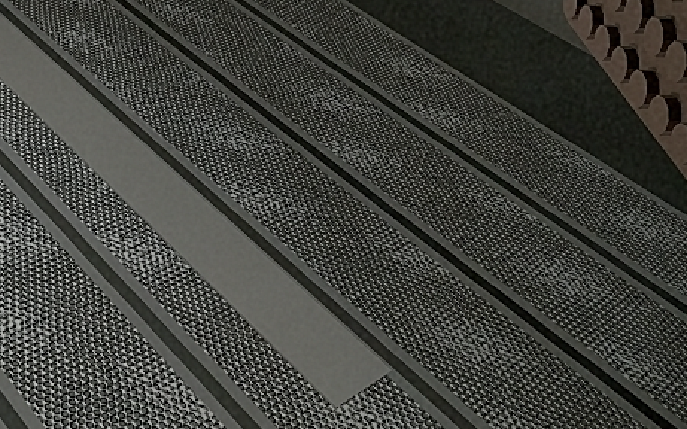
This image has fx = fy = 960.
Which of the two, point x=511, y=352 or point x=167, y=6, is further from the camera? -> point x=167, y=6
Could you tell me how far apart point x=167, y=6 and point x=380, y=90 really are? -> 1.3 ft
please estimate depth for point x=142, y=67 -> 4.8 ft
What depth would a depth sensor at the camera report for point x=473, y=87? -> 5.4 ft
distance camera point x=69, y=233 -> 3.8 ft
